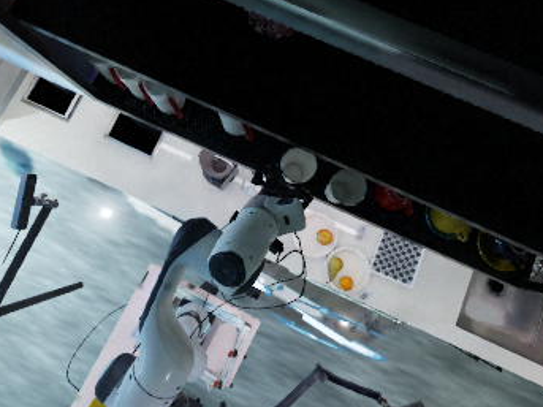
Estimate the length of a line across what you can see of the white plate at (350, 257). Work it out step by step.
Physical span ≈ 21.9 cm
Opposite edges: (324, 270), (370, 270)
Span in pixels = 370 − 324 = 46 px
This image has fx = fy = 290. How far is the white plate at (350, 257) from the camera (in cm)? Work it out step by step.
Distance = focal length × physical span / span in pixels = 290 × 21.9 / 46 = 138.1 cm
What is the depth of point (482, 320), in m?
1.530
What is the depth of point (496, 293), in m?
1.549
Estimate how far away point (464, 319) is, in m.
1.531
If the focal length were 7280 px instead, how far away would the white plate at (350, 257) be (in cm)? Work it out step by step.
Distance = focal length × physical span / span in pixels = 7280 × 21.9 / 46 = 3465.9 cm
